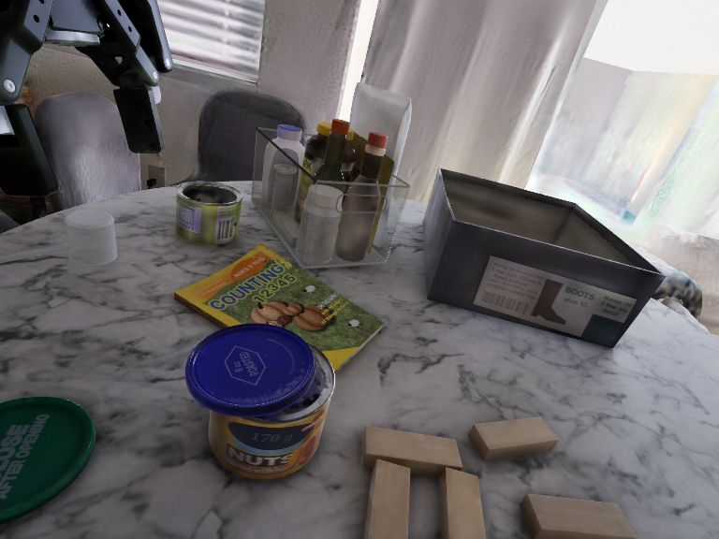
(1) Compute the depth of the wooden block at <425, 459> in camera coordinates. [cm] Just the number.
Solution: 29.8
(2) How far back from the lens is the dark box at <532, 251>, in cm? Just the number.
Solution: 49.0
(3) What's the straight distance from point <113, 503> over to the open green can at <201, 218>, in cm? Just the number.
Solution: 34.6
(4) Now find how far the clear organizer tray at <283, 182> is from point <711, 341>. [cm] Just the number.
Solution: 71.3
